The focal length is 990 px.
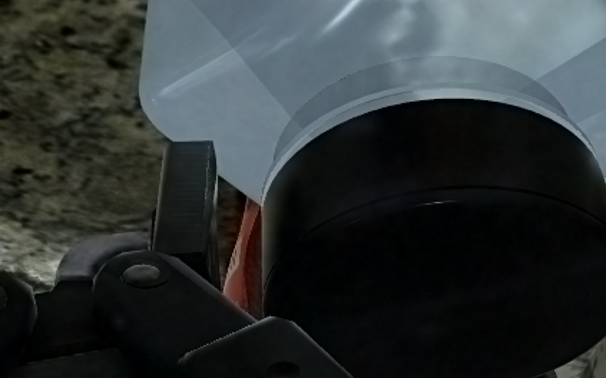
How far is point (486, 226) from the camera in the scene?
0.134 m

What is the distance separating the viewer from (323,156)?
0.469ft

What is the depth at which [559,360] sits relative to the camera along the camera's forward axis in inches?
6.41

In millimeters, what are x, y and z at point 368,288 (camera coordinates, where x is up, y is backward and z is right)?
(-14, -145, 9)

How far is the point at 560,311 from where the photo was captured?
0.496 feet

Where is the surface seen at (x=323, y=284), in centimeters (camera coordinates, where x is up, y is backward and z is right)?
(-1.4, -14.3, 0.3)

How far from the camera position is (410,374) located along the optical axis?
0.543 feet

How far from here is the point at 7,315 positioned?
4.21 inches

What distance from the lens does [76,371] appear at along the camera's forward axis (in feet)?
0.364

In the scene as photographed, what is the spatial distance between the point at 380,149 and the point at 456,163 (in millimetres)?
11

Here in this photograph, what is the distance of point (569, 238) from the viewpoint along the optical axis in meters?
0.136

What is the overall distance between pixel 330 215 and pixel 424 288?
20 millimetres

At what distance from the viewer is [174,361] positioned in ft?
0.326

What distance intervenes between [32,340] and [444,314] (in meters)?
0.065

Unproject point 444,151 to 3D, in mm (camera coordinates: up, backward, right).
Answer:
(5, -135, 19)
